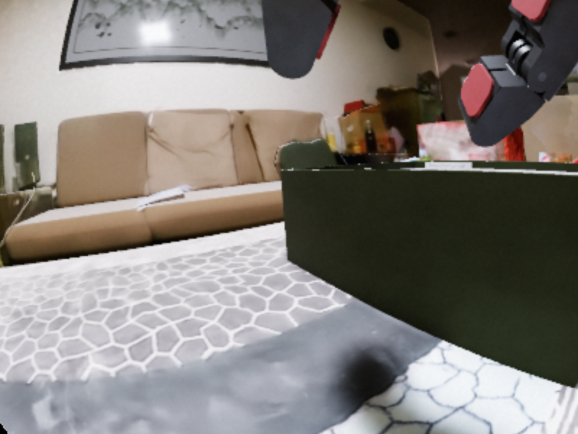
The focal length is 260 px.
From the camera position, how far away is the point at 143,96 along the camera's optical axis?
147.7cm

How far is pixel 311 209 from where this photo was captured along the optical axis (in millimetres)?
277

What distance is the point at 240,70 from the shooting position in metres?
1.771

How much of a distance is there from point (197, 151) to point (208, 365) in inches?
54.68

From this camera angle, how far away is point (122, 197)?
1240 mm

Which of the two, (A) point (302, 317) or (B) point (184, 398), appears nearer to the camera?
(B) point (184, 398)

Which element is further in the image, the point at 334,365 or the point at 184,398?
the point at 334,365

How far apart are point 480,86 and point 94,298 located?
39.8 centimetres

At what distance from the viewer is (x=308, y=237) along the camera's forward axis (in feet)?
0.958

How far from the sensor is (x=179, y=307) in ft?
0.776

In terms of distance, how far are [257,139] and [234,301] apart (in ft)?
4.876

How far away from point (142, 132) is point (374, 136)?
5.403 feet

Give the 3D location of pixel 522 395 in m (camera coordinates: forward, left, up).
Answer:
(0.082, -0.126, -0.106)

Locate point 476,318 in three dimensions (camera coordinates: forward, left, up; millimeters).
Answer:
(129, -116, -68)

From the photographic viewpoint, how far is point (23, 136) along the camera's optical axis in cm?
92.4

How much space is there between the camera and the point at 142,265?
1.134 ft

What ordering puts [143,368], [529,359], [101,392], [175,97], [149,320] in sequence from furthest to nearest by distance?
[175,97]
[149,320]
[143,368]
[101,392]
[529,359]
